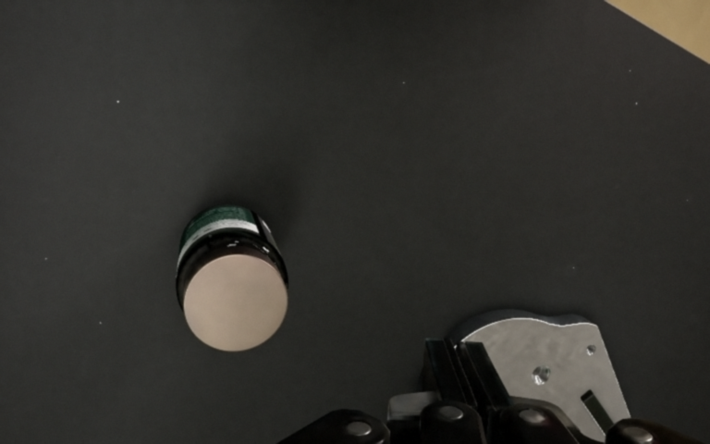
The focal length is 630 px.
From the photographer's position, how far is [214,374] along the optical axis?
0.46m

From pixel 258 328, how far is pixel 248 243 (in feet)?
0.16

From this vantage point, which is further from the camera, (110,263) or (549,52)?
(549,52)

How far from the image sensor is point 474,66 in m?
0.45

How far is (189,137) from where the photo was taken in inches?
16.44

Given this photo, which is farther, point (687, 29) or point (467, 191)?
point (687, 29)

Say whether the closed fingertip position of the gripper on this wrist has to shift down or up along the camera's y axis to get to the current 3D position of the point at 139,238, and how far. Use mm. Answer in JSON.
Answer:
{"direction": "up", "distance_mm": 30}

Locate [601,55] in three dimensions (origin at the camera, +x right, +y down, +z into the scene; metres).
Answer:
(0.187, -0.126, 0.476)

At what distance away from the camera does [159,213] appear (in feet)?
1.39

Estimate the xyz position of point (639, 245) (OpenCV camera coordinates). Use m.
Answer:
(0.238, 0.020, 0.523)

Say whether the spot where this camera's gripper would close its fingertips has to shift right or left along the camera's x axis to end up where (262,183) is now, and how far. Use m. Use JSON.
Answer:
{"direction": "left", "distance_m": 0.090}

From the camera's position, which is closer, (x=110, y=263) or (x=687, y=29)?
(x=110, y=263)

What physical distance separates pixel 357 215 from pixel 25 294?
0.23 metres

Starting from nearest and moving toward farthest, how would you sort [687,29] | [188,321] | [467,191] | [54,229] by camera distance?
1. [188,321]
2. [54,229]
3. [467,191]
4. [687,29]

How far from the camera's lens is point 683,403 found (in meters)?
0.57

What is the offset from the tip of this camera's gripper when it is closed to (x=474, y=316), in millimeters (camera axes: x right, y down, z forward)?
(70, 35, 332)

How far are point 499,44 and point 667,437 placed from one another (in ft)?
1.25

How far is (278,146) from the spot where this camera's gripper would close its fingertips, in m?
0.29

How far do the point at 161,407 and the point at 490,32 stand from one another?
36.1cm

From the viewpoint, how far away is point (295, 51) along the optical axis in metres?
0.42

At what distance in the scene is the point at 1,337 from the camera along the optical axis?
41.7 cm

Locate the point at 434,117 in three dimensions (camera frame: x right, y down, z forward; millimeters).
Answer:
(58, -76, 455)

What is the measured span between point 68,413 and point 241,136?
0.23 m

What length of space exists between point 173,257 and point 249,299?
125 mm

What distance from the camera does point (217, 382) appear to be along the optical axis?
0.46 m

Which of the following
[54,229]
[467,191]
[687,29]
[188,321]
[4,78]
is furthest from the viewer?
[687,29]

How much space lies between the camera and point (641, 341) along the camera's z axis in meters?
0.55
